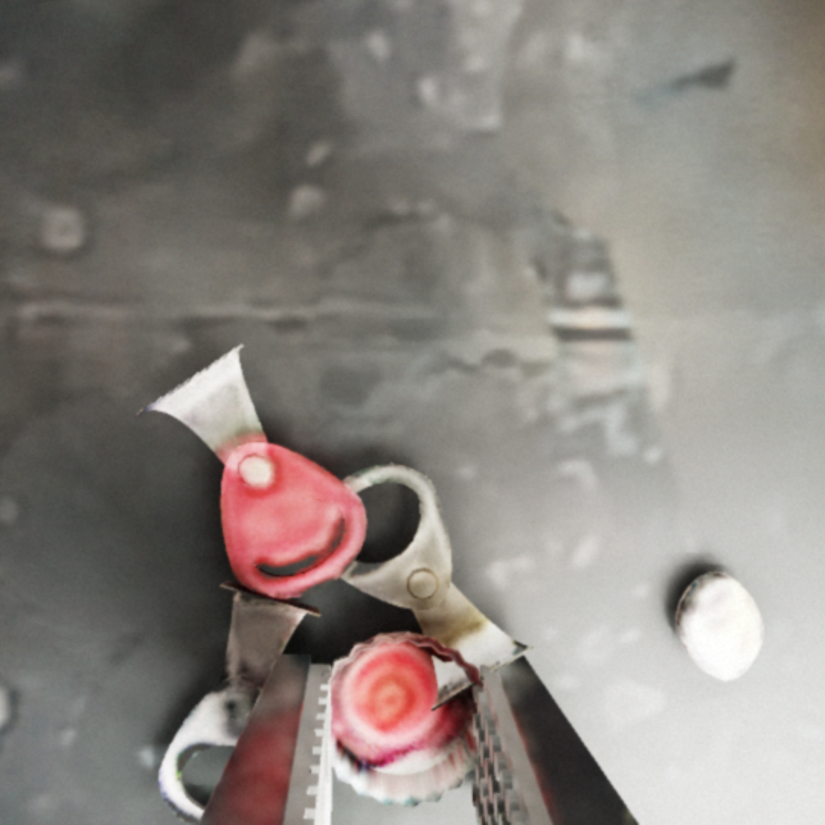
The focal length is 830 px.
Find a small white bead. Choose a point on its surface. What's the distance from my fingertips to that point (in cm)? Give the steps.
Where the fingertips would meet: at (402, 741), depth ≈ 12.0 cm
Small white bead: at (722, 609), depth ≈ 11.9 cm
Ahead = object depth - fingertip depth = 11.9 - 12.0 = -0.1 cm
Right of the fingertips ≈ 4.6 cm
Down from the fingertips ≈ -1.9 cm
Total distance = sqrt(ahead^2 + right^2 + down^2) = sqrt((-0.1)^2 + 4.6^2 + (-1.9)^2) = 5.0 cm
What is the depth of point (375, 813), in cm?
12.6
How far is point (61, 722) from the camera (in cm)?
12.4
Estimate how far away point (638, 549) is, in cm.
12.3
